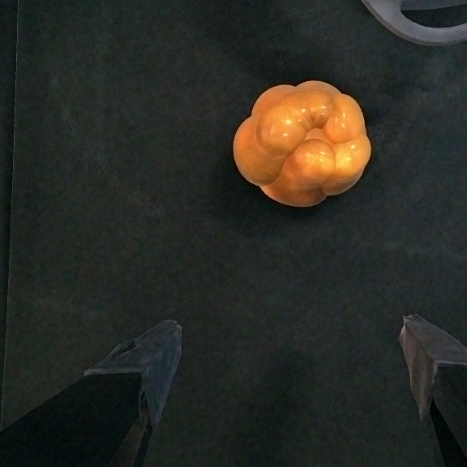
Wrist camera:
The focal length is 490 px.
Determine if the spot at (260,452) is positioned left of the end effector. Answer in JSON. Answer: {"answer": true}
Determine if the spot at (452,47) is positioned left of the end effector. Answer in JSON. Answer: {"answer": false}
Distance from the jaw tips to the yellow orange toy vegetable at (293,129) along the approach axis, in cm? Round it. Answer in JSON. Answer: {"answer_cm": 4}
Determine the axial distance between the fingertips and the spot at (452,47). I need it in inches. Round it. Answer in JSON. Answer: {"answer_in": 4}
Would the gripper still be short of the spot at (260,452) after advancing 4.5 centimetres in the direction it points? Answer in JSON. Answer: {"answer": false}
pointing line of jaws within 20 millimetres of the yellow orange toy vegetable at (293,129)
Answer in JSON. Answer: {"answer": false}
